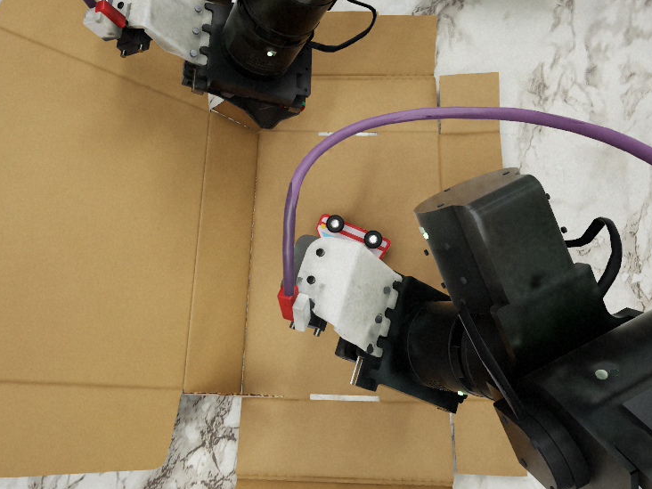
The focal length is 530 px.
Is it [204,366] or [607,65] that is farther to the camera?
[607,65]

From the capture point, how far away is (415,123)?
0.534m

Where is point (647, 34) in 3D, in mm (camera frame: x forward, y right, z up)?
(558, 338, 221)

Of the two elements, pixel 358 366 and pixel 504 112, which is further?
pixel 358 366

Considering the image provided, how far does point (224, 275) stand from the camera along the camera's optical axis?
1.551 feet

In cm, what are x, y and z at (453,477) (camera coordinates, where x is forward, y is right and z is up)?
(43.5, 10.5, -19.1)

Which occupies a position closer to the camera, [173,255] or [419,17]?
[173,255]

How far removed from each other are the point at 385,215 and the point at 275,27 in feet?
0.708

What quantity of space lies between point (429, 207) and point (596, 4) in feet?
1.469

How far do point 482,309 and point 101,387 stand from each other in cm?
27.6

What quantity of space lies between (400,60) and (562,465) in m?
0.440

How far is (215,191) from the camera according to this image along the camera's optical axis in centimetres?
48.2

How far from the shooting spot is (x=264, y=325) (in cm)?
48.1

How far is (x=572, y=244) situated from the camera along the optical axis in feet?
1.011

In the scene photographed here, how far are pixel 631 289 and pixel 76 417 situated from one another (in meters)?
0.470

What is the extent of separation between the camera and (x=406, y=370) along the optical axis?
34.5 centimetres

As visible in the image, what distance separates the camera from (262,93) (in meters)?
0.410

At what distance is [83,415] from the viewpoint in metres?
0.367

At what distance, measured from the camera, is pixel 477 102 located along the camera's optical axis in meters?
0.523

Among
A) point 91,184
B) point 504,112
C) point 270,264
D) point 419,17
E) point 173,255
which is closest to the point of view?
point 504,112

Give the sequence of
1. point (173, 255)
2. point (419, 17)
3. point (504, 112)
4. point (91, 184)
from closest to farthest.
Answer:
point (504, 112) < point (91, 184) < point (173, 255) < point (419, 17)

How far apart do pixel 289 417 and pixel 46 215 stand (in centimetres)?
25.3

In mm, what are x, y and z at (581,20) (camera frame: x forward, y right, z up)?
(566, 272, 240)
